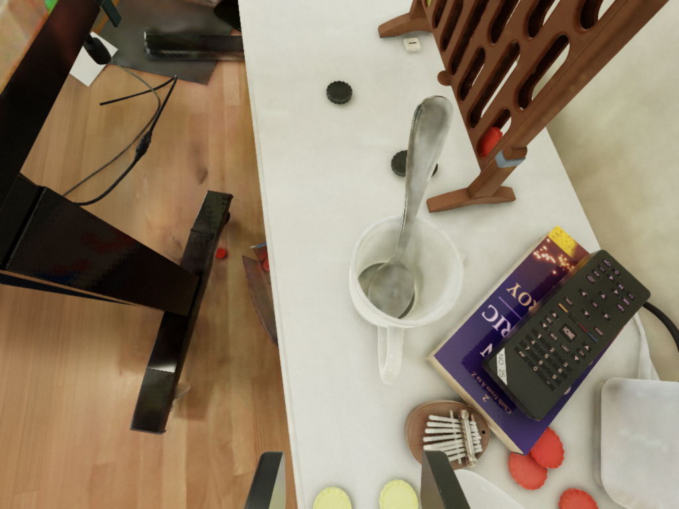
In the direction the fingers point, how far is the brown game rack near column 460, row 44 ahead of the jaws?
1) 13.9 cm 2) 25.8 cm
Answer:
2
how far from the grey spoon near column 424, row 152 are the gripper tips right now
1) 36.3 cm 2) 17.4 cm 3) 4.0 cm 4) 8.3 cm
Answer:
2
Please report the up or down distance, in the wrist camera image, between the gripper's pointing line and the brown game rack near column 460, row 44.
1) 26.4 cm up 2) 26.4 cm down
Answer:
1
